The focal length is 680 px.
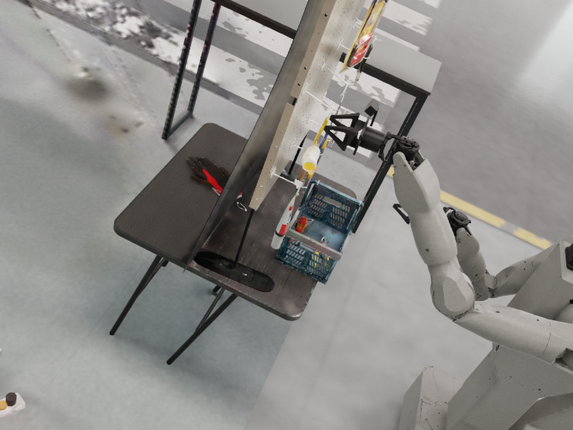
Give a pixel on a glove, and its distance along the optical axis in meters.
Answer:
[203, 166], 2.491 meters

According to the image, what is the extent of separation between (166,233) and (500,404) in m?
1.277

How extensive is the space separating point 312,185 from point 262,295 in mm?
462

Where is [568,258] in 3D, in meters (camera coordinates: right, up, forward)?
(0.832, -0.129, 1.998)

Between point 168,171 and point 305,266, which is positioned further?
point 168,171

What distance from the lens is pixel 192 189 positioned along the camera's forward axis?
2.405 meters

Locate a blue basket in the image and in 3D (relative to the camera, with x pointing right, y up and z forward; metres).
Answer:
(336, 247), at (0.177, -0.116, 2.413)

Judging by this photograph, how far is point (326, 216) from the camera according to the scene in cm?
246.0

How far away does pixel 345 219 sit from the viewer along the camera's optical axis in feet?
8.021

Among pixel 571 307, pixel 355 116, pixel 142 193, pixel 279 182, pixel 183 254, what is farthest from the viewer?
pixel 279 182

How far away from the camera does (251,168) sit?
235.9 centimetres

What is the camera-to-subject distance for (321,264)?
223.0 cm

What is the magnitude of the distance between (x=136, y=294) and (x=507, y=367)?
1.341 metres

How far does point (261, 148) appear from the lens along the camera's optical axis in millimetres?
2293

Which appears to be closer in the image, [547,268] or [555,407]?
[547,268]

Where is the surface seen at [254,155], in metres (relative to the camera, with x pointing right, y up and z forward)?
(-0.105, 0.191, 2.182)

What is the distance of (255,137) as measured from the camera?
188.3cm

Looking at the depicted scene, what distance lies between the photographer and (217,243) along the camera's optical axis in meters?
2.249

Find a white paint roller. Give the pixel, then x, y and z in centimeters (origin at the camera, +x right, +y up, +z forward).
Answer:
(312, 151), at (7.4, 17.7, 187.9)

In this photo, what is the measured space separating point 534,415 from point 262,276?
3.647 feet

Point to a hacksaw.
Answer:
(363,33)
